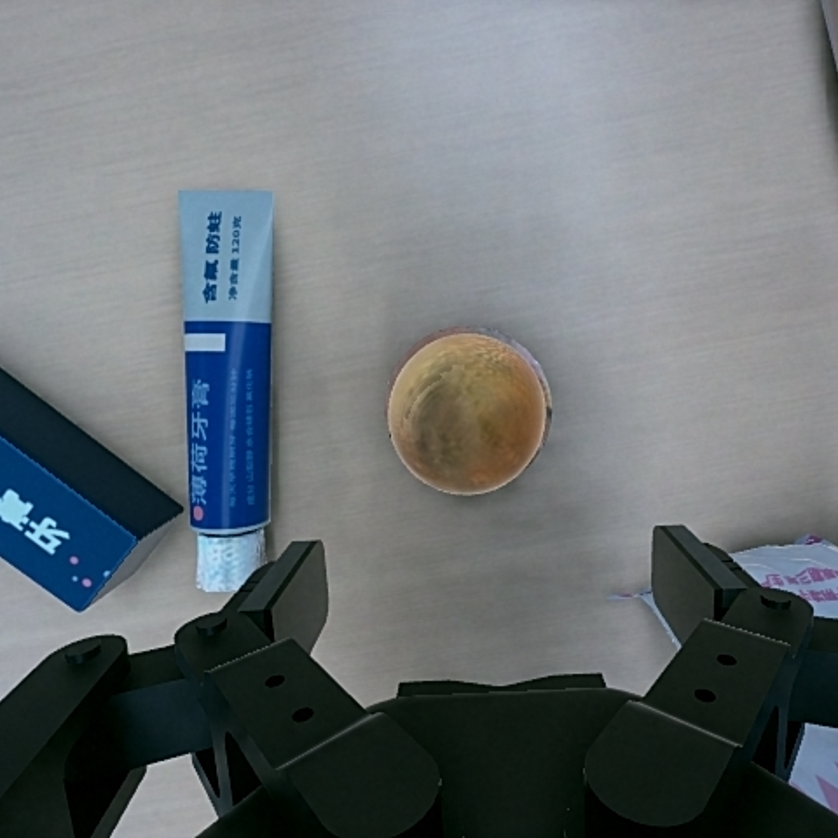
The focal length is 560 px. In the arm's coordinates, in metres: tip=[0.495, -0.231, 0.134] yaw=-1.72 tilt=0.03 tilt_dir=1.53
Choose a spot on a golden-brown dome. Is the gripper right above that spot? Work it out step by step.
Golden-brown dome: pixel (456, 397)
Going straight down, the gripper lands at: (490, 474)
Offset right in the image ≈ -0.013 m
Offset up in the image ≈ 0.032 m
Image right, in the arm's axes = (cos(yaw), sin(yaw)) = (cos(-1.72), sin(-1.72)) = (-0.149, -0.989)
Image up, in the arm's axes = (-sin(yaw), cos(yaw)) = (0.989, -0.149)
Move = offset right · image right + offset up · image up = -0.013 · (-0.149, -0.989) + 0.032 · (0.989, -0.149) = (0.034, 0.008) m
Target = tip + move = (0.495, -0.231) + (0.034, 0.008) = (0.529, -0.223) m
Length of the move = √(0.034² + 0.008²) = 0.035 m
Lined up (within 0.02 m)? 0.035 ≥ 0.02, so no
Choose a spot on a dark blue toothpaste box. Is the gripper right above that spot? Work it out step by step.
Dark blue toothpaste box: pixel (37, 458)
Going straight down, the gripper lands at: (490, 474)
Offset right in the image ≈ -0.199 m
Offset up in the image ≈ 0.008 m
Image right, in the arm's axes = (cos(yaw), sin(yaw)) = (cos(-1.72), sin(-1.72)) = (-0.149, -0.989)
Image up, in the arm's axes = (-sin(yaw), cos(yaw)) = (0.989, -0.149)
Move = offset right · image right + offset up · image up = -0.199 · (-0.149, -0.989) + 0.008 · (0.989, -0.149) = (0.038, 0.196) m
Target = tip + move = (0.495, -0.231) + (0.038, 0.196) = (0.533, -0.035) m
Length of the move = √(0.038² + 0.196²) = 0.200 m
Lined up (within 0.02 m)? 0.200 ≥ 0.02, so no
